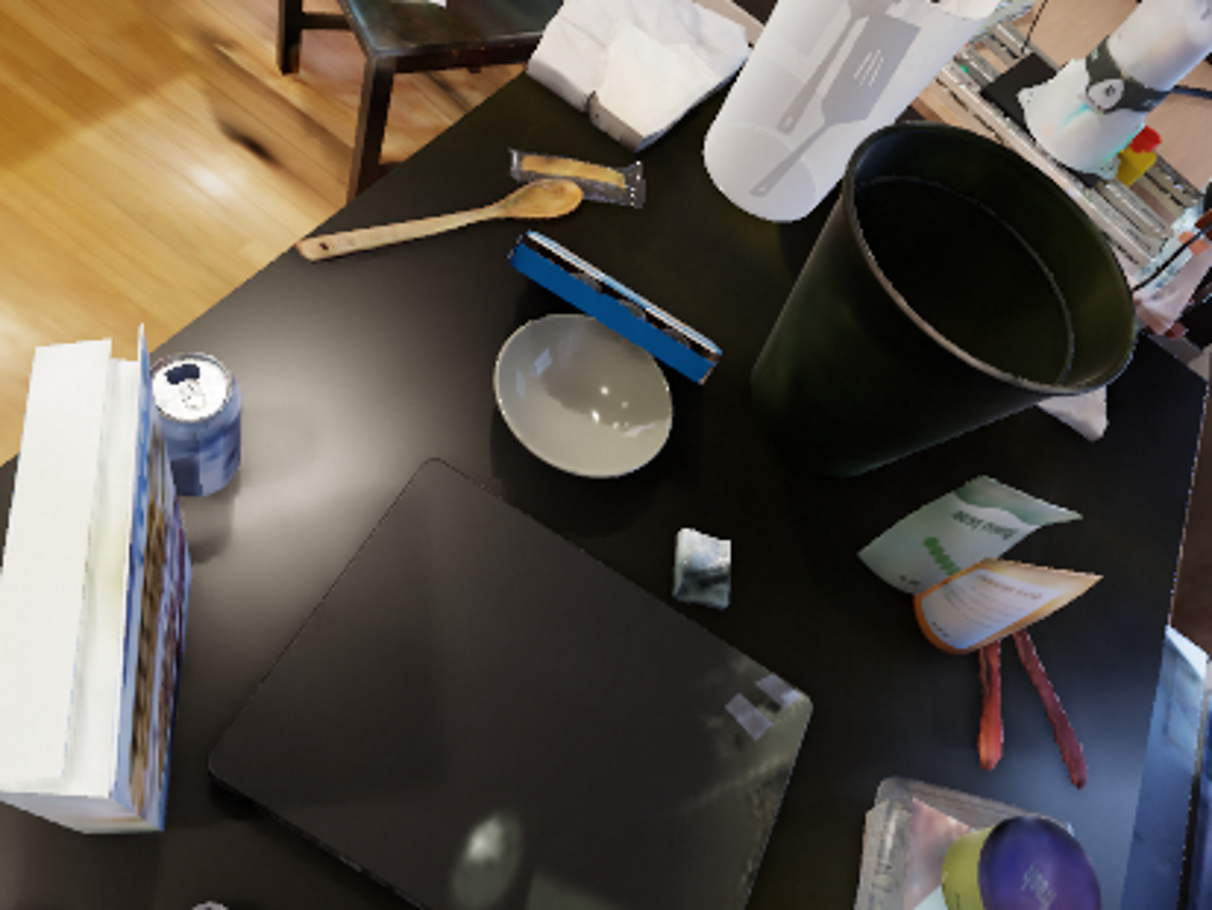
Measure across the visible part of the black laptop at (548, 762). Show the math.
Actual size ≈ 38.3 cm
Edge pixels: (314, 611), (750, 892)
Size in pixels = √((750 - 314)² + (892 - 611)²) = 519 px
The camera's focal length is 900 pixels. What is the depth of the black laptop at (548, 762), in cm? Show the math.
Distance from the camera = focal length · actual size / size in pixels = 900 · 38.3 / 519 = 66.4 cm
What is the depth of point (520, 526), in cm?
74.3
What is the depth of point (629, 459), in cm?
79.0
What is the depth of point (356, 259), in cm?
84.6
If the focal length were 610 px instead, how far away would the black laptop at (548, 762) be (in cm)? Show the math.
Distance from the camera = focal length · actual size / size in pixels = 610 · 38.3 / 519 = 45.0 cm
